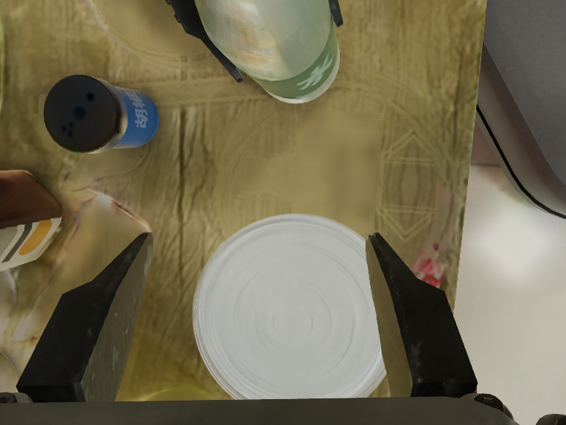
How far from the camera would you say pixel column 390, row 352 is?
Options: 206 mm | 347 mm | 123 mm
123 mm
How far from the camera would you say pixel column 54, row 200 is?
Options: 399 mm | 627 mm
399 mm
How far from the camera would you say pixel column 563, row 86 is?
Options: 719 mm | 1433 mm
719 mm
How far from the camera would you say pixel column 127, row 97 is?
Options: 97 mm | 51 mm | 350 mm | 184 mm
350 mm
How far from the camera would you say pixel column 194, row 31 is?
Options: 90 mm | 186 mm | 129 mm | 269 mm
269 mm
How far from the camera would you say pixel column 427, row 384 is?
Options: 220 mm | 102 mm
102 mm
